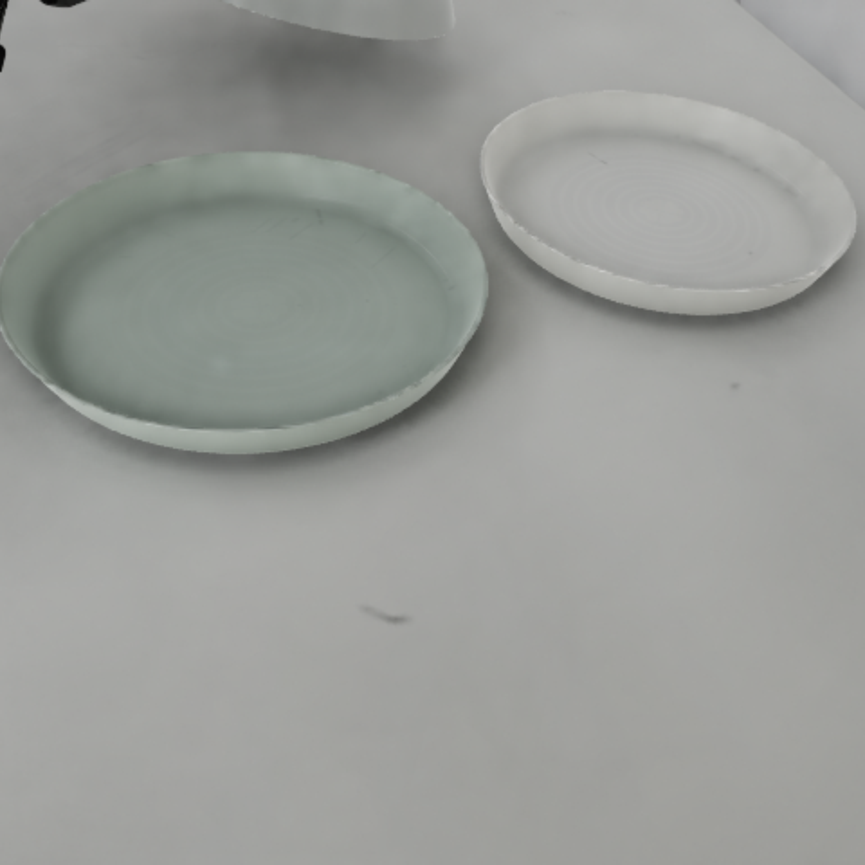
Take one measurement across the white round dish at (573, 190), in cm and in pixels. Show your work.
Actual span ≈ 18.5 cm
Opposite edges: (479, 166), (852, 240)
Span in the image = √((852 − 479)² + (240 − 166)²) = 380 px
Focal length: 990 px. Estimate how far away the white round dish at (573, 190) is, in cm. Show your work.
Distance = focal length × actual span ÷ span in the image = 990 × 18.5 ÷ 380 = 48.2 cm
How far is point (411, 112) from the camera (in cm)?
54.7
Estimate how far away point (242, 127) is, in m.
0.513
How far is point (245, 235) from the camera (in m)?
0.439
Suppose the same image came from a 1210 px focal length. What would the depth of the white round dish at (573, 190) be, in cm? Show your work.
Distance = focal length × actual span ÷ span in the image = 1210 × 18.5 ÷ 380 = 58.9 cm
